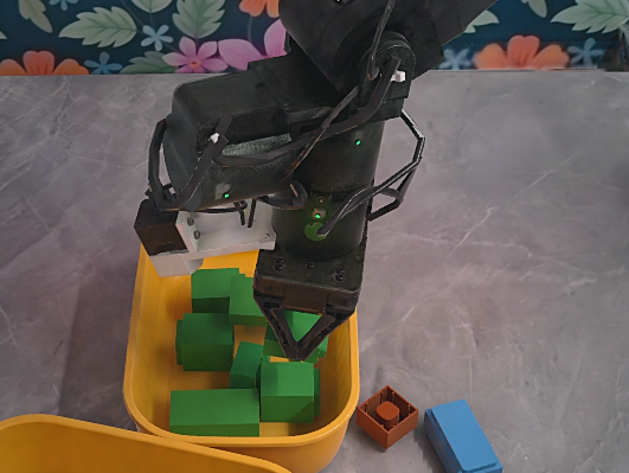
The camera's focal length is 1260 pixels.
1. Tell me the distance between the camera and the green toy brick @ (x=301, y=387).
about 914 millimeters
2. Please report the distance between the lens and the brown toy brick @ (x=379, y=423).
about 920 millimeters
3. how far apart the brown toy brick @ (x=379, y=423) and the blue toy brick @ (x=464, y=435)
about 63 millimeters
